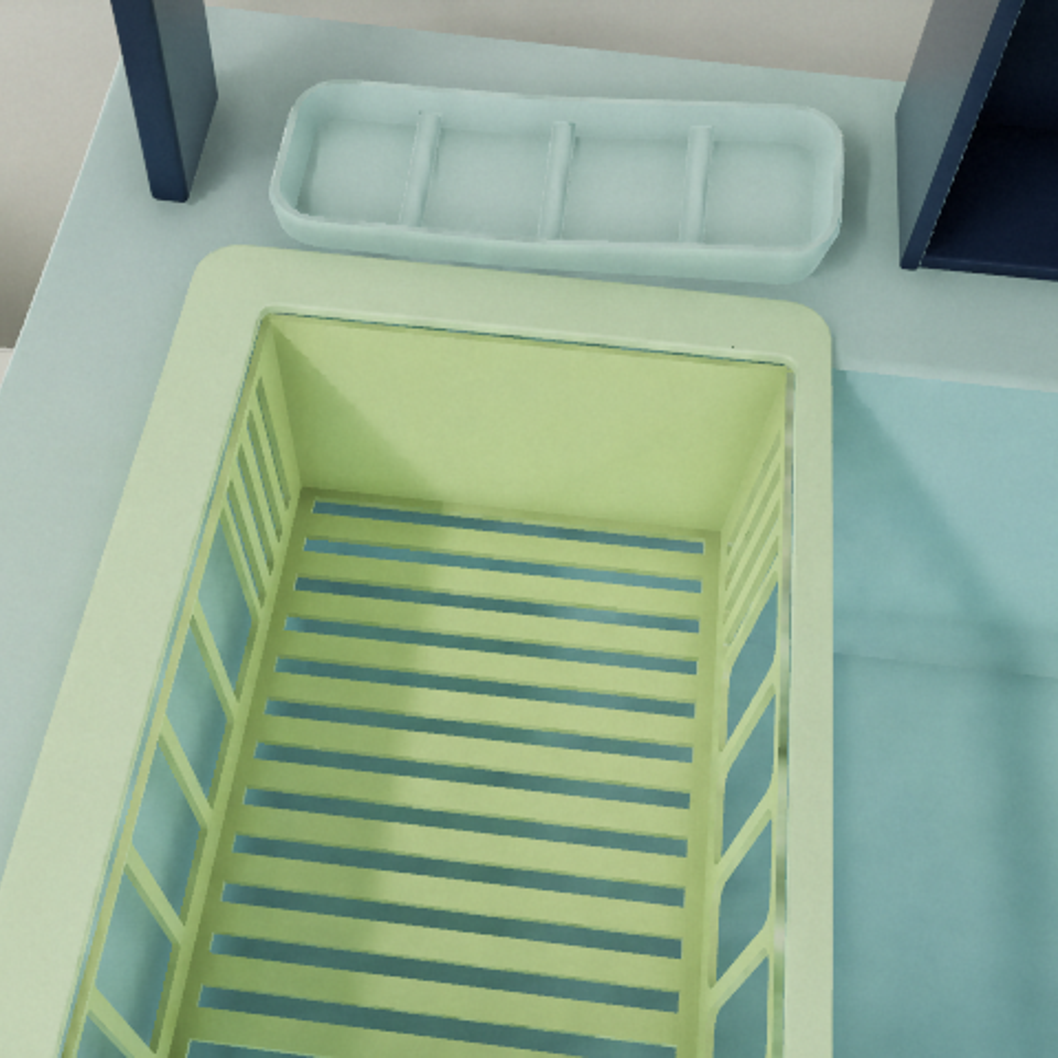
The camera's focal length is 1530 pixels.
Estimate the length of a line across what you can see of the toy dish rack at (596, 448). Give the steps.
Physical size ≈ 13.1 cm
Edge pixels: (73, 651), (832, 651)
Apparent size = 832 − 73 = 759 px
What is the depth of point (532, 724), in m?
0.319
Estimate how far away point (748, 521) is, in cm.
31.6
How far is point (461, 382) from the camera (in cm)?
31.3
